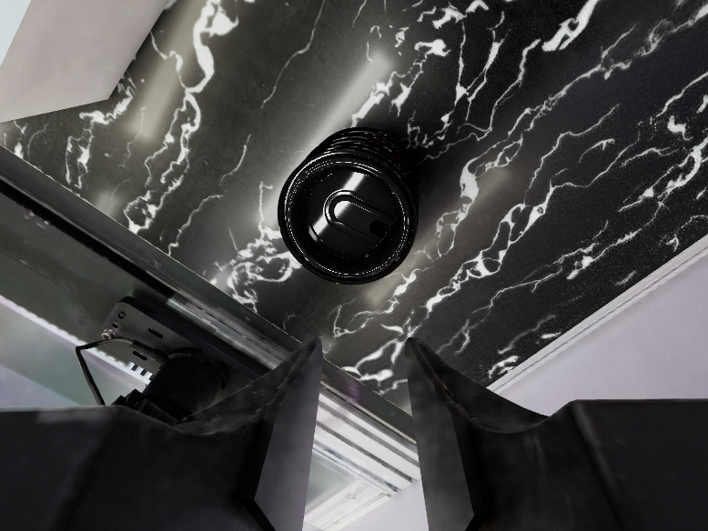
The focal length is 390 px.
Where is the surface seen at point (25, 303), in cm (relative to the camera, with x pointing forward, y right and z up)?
(42.4, -34.3, -4.0)

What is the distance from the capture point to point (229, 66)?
0.294 m

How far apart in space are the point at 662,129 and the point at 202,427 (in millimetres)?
354

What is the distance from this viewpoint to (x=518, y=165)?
301 mm

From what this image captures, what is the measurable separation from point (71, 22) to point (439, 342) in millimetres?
363

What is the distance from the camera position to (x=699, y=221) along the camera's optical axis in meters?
0.304

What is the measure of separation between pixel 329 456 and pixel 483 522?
483mm

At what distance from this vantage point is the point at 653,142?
0.281m

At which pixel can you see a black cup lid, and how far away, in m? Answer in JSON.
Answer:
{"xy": [341, 197], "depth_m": 0.260}

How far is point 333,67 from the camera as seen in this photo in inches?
11.22

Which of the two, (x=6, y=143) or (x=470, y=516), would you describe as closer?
(x=470, y=516)

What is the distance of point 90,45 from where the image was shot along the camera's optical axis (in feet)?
0.790

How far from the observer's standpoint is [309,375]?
12.3 centimetres

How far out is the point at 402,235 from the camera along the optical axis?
9.75 inches

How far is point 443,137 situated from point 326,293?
0.588 feet

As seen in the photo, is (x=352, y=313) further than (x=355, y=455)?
No

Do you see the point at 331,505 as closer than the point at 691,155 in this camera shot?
No

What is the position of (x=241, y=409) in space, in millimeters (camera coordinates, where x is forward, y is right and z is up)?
(82, -23, -30)
